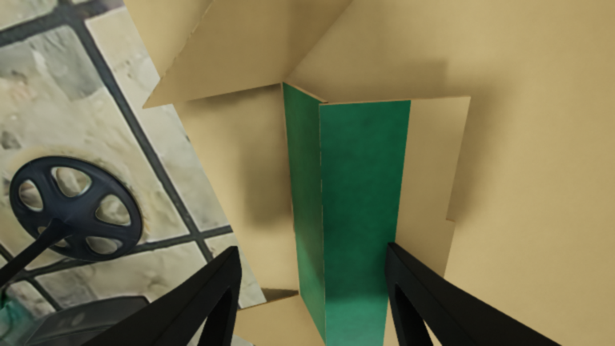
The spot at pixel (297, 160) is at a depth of 12 centimeters.
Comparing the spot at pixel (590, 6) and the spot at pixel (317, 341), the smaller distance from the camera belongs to the spot at pixel (590, 6).
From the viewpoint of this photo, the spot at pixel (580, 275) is 16 centimeters away.
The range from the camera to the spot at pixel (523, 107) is 12 centimeters.
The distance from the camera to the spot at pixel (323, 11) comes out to 10 centimeters.
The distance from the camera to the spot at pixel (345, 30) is 11 centimeters.
